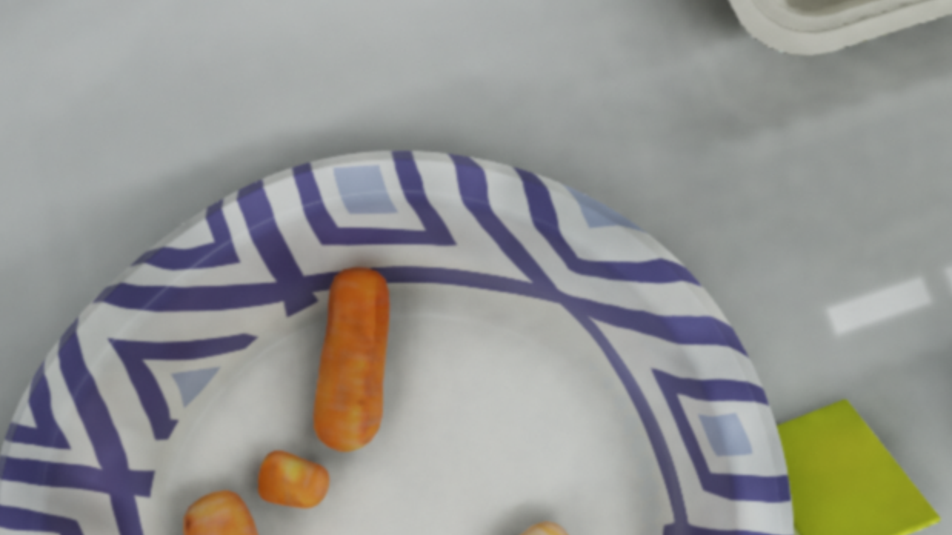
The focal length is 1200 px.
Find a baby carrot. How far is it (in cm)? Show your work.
Location: (356, 360)
Edges: (345, 451), (358, 267)
Size in pixels = √((358 − 345)² + (451 − 267)²) = 184 px
Physical size ≈ 3.9 cm
Depth = focal length × physical size / size in pixels = 1200 × 3.9 / 184 = 25.4 cm
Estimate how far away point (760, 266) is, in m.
0.27
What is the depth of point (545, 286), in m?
0.25
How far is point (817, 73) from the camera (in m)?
0.28
